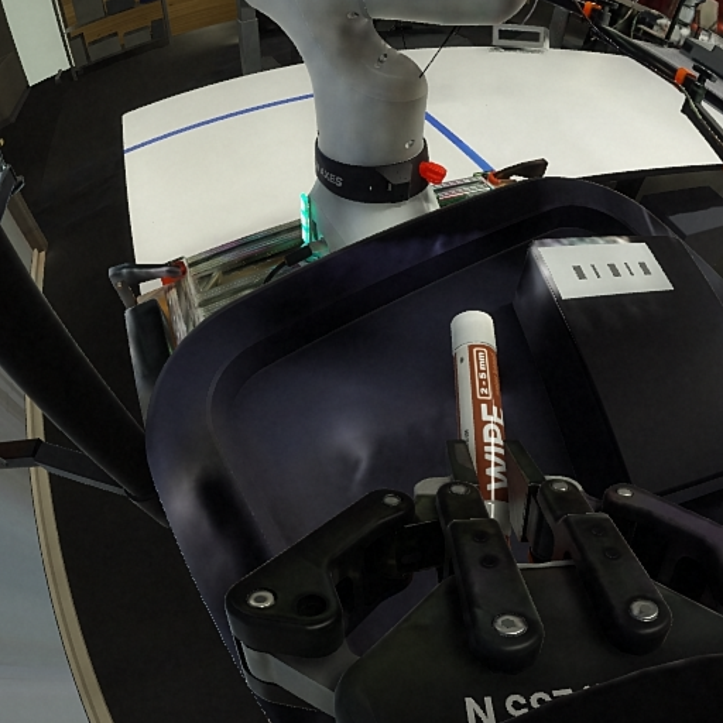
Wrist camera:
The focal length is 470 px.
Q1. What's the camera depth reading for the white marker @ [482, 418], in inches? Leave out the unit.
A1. 6.4

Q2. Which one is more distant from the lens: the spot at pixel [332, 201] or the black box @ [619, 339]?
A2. spot at pixel [332, 201]

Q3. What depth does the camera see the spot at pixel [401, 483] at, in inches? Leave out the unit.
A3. 9.1

